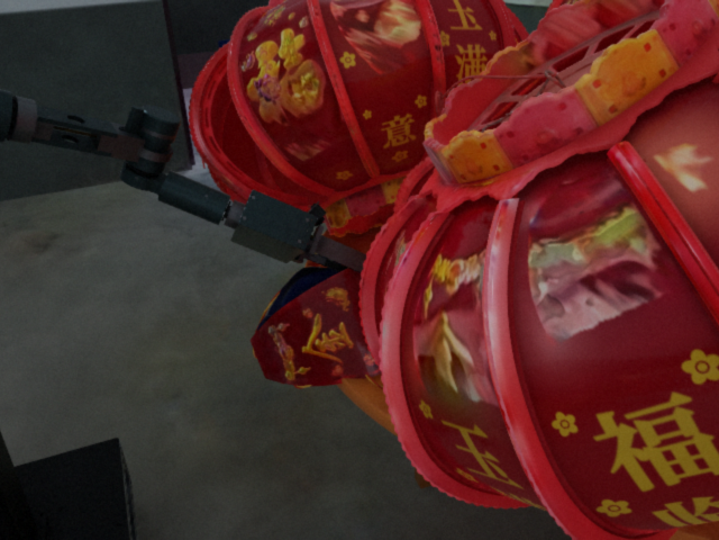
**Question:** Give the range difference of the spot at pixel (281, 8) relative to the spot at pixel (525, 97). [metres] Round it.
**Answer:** It's 0.35 m farther away.

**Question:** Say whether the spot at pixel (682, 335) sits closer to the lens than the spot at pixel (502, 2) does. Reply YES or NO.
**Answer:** YES.

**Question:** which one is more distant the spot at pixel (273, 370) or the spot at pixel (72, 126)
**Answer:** Farther: the spot at pixel (273, 370)

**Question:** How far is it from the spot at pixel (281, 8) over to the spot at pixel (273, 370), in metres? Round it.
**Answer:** Straight line: 0.53 m.

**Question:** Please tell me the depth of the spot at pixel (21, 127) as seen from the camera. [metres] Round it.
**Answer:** Estimated at 0.70 m.

